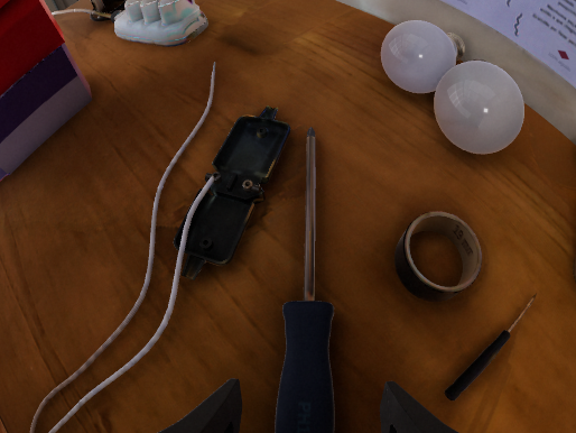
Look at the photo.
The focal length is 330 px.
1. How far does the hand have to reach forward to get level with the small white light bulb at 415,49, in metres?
Looks like 0.123 m.
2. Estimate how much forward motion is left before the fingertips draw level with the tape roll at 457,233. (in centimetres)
Something like 7.4 cm.
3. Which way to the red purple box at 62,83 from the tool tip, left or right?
The red purple box at 62,83? left.
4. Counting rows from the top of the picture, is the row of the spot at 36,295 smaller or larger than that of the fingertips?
The row number is smaller for the spot at 36,295.
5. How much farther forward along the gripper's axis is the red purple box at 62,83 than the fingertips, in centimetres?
About 13.2 cm, forward only.
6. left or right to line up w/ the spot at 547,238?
Right, judging by the image.
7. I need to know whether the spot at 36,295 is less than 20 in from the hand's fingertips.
yes
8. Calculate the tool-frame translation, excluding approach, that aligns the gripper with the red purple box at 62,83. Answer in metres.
Move 0.196 m left and 0.138 m up.
